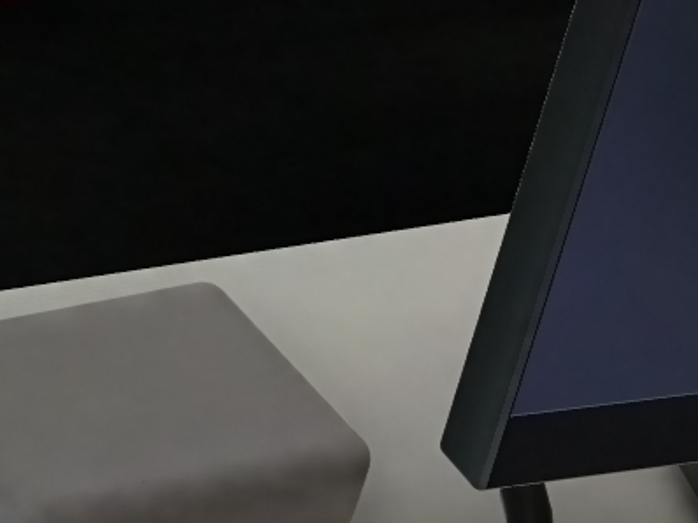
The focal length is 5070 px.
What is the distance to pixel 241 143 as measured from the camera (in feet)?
7.30

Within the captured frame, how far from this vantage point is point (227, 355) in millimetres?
726

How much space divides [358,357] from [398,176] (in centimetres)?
145.8

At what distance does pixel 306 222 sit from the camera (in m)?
2.19

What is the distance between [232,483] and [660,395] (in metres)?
0.15

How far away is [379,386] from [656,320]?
8.90 inches

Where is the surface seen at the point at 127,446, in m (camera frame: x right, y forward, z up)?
(-0.031, 0.702, -0.026)

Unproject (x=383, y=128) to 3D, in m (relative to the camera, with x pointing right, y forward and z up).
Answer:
(0.015, 2.266, 0.059)

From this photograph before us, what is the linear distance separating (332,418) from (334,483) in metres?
0.01

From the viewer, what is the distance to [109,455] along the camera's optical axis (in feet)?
2.29

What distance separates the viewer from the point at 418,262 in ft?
2.64

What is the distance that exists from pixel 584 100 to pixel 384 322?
262mm

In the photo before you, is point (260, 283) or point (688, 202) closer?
point (688, 202)

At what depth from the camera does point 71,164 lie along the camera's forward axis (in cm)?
217.8

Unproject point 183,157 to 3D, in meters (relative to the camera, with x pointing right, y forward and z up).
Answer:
(-0.072, 2.205, 0.045)

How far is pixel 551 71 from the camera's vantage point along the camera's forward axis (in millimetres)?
2344

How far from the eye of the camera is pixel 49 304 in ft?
2.53

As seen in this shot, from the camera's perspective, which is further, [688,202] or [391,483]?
[391,483]

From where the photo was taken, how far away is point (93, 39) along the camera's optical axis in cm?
226.6

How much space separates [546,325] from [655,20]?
0.04m
